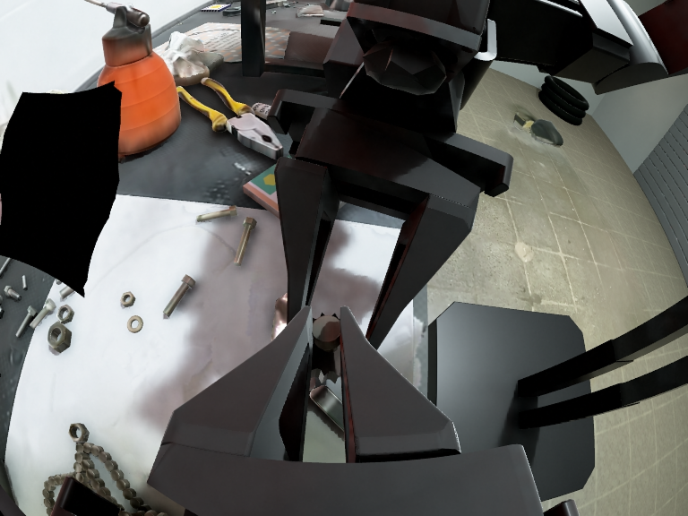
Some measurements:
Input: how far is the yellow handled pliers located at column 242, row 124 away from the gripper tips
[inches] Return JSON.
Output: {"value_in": 8.7}
